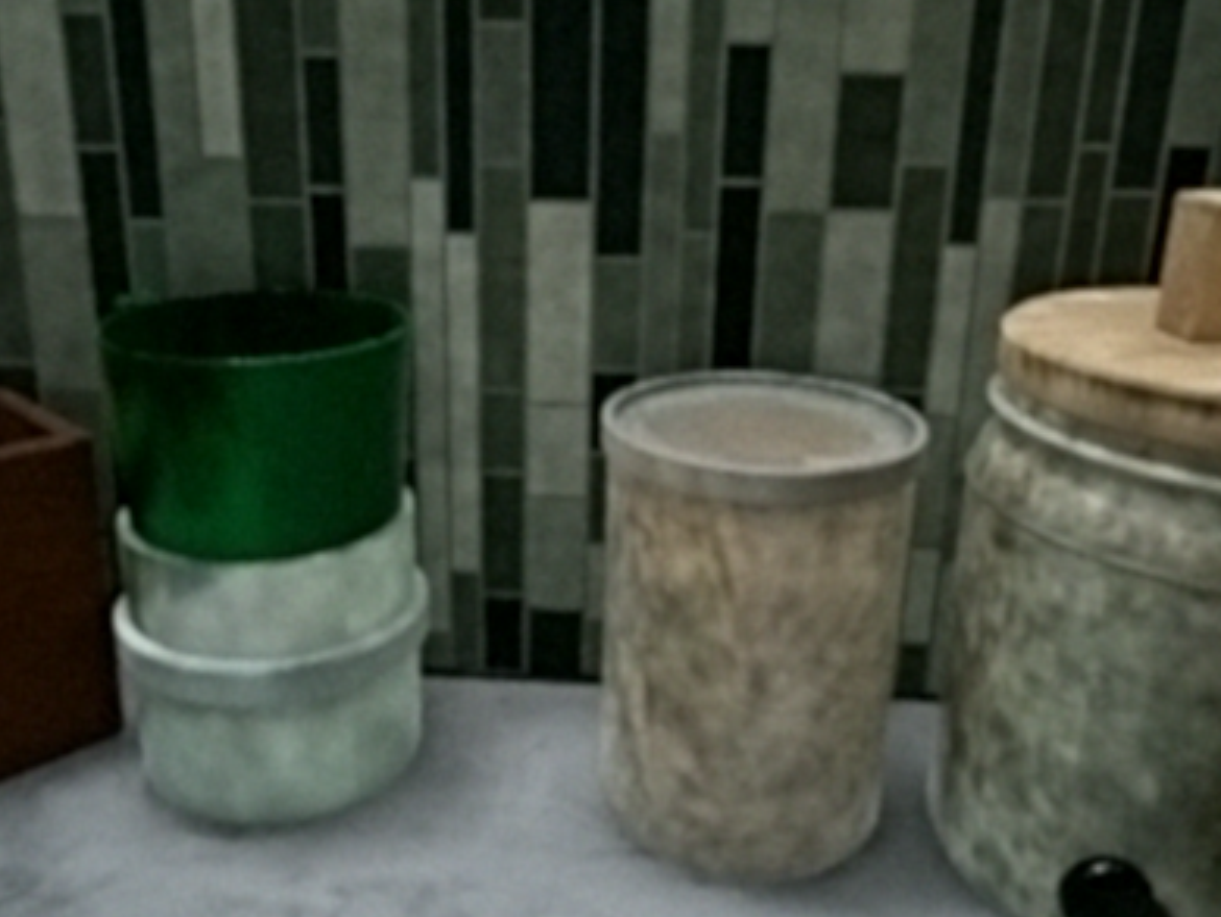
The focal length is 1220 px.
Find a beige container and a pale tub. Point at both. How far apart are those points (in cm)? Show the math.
Beige container: pixel (762, 783), depth ≈ 38.8 cm
Pale tub: pixel (277, 733), depth ≈ 41.6 cm
Offset in the image plane ≈ 16.2 cm
Depth offset = 41.6 − 38.8 = 2.8 cm
Total distance = √(offset in the image plane² + depth offset²) = √(16.2² + 2.8²) = 16.4 cm
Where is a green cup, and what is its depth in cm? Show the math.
Location: (277, 414)
Edges: (109, 425), (407, 425)
Span in pixels = 407 − 109 = 298 px
True span ≈ 9.8 cm
Distance from the camera = focal length × true span / span in pixels = 1220 × 9.8 / 298 = 40.1 cm
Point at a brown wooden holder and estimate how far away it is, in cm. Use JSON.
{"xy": [1, 608], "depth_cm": 43.2}
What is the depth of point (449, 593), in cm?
51.5
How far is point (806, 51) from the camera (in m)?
0.435
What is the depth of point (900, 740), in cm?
48.3
